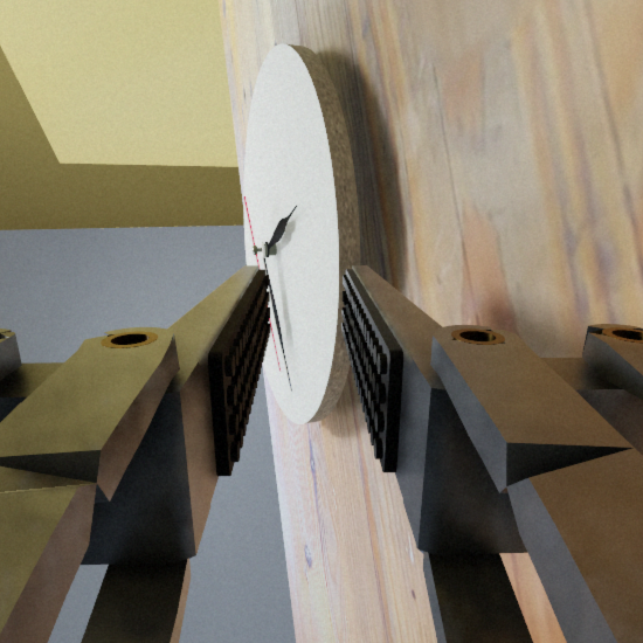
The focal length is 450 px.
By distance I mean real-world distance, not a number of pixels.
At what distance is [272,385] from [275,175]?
0.137 meters

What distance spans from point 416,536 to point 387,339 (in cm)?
2.7

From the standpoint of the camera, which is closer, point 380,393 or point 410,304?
point 380,393

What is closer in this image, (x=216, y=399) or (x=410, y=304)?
(x=216, y=399)

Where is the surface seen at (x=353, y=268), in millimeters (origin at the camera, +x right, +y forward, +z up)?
(9, 130, 15)

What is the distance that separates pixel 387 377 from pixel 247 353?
0.028 meters

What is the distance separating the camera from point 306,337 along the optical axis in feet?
0.729

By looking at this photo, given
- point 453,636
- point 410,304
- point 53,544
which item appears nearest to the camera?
point 53,544

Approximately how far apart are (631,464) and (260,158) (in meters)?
0.285

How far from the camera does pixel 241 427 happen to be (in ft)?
0.249

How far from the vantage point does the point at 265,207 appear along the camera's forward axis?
28.1cm

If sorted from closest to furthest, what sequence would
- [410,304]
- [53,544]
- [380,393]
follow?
[53,544] < [380,393] < [410,304]

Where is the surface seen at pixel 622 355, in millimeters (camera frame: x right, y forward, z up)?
(32, 47, -4)

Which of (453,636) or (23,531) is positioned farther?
(453,636)

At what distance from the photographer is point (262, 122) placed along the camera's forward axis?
0.269 metres

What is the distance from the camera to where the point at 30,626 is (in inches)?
0.75

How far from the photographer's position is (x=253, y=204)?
317 millimetres

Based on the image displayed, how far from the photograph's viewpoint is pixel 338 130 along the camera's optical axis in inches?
6.91

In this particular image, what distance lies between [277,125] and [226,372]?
0.674 ft

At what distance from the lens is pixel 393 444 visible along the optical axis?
2.65 inches

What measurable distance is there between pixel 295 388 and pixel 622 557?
9.28 inches

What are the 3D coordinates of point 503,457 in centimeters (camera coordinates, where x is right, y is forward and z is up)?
(1.2, 3.0, -0.9)

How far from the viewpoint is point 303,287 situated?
22.0 cm
